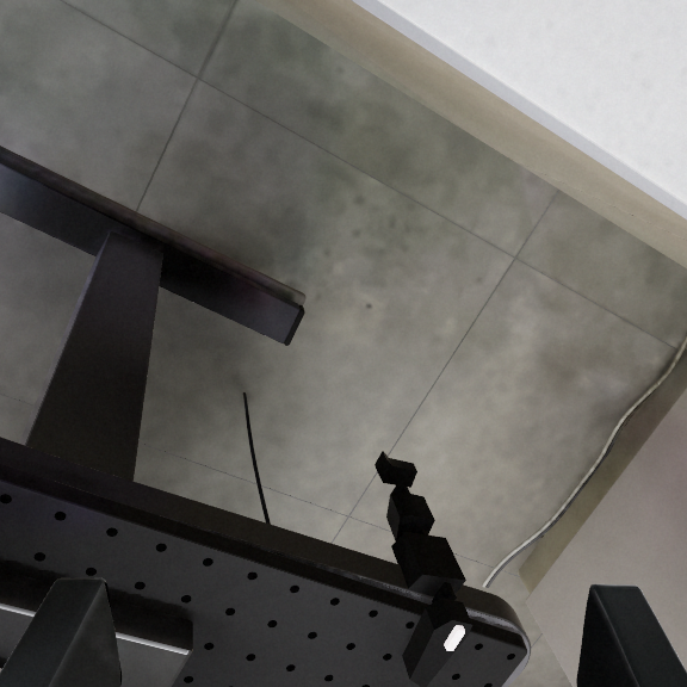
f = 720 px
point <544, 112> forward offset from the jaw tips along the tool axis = 198 mm.
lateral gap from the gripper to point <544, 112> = 75 mm to the right.
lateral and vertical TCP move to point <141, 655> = 121 mm to the left, then 235 mm down.
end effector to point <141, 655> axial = 226 mm.
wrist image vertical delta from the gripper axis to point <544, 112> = 64 mm up.
